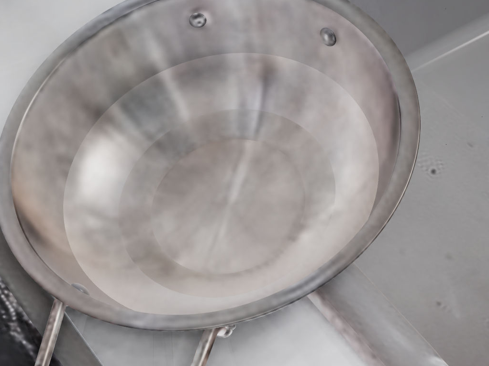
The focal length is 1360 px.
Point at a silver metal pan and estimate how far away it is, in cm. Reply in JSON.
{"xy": [135, 216], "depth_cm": 33.6}
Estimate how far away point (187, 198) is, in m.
0.34
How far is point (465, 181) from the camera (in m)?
0.42
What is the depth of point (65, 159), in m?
0.34
